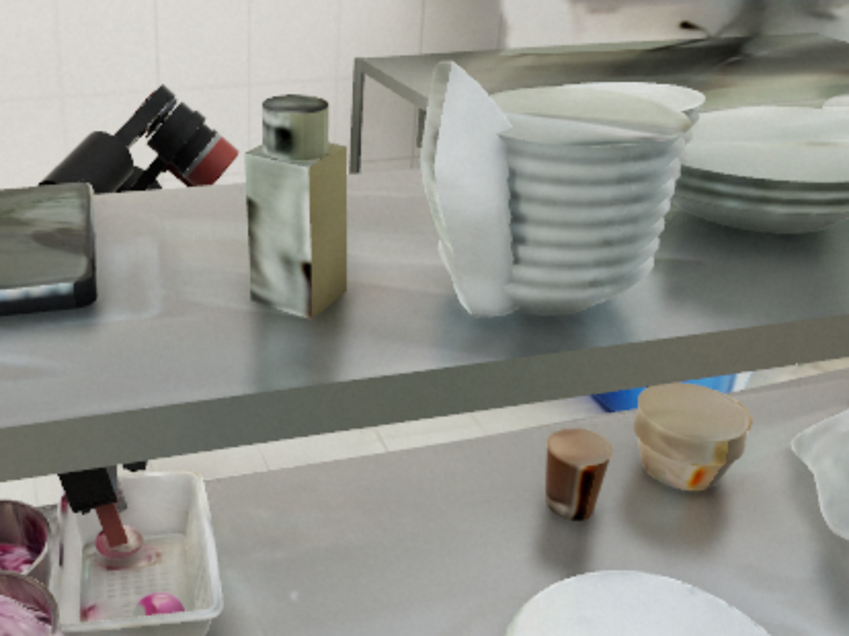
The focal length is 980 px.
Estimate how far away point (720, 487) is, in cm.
117.3
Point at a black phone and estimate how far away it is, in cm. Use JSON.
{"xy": [19, 257], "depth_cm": 57.2}
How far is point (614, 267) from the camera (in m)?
0.510
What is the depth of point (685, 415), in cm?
115.9
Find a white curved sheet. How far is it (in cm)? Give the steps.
Location: (468, 138)
Edges: (463, 69), (472, 315)
Size in pixels = √((472 - 463)² + (315 - 69)²) = 246 px
Actual size ≈ 13.0 cm
Distance from the camera = focal length · actual size / size in pixels = 980 · 13.0 / 246 = 51.8 cm
